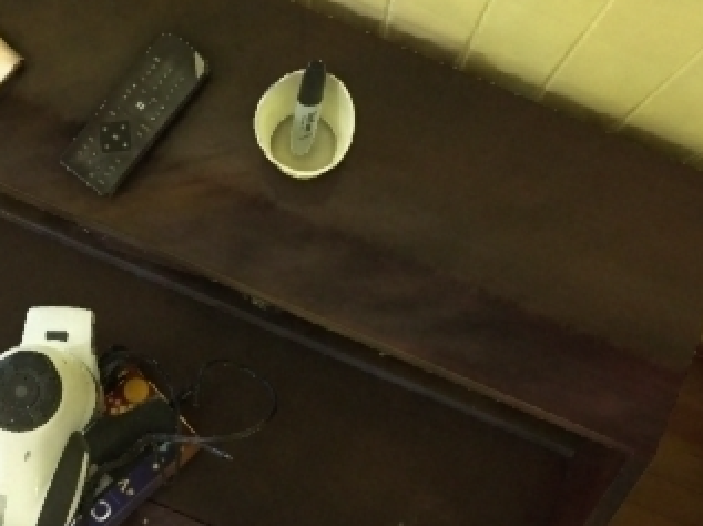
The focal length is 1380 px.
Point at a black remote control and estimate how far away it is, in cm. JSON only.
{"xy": [107, 154], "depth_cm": 125.8}
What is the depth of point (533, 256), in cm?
128.6
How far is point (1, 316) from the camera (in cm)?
151.7
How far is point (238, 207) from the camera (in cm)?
128.3
